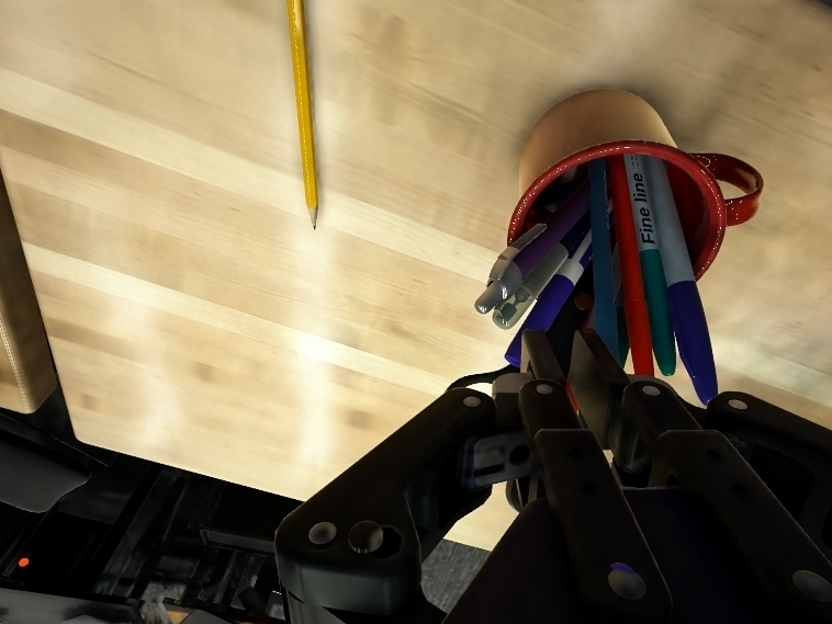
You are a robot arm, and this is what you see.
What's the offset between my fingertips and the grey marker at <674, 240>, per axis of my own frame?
0.065 m to the right, 0.022 m up, 0.069 m forward
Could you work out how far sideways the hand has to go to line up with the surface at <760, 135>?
0.127 m to the right
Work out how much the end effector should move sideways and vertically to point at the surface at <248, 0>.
0.133 m to the left, 0.126 m up
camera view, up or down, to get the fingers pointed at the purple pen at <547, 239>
Up
